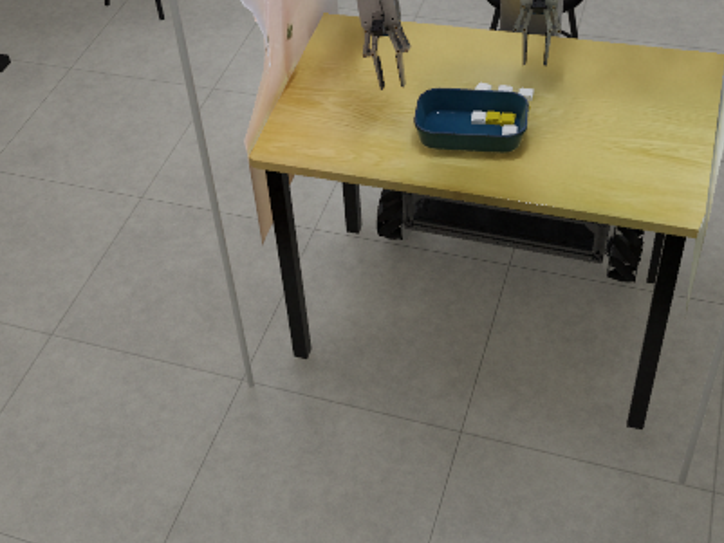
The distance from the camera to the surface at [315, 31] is 8.8 feet.
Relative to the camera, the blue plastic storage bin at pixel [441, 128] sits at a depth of 7.8 feet.
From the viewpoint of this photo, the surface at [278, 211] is 8.2 feet away.
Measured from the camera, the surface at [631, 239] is 9.5 feet away.
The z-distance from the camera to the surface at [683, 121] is 7.7 feet.
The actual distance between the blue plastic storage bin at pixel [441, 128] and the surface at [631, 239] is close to 2.6 feet.
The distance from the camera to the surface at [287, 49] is 8.3 feet.
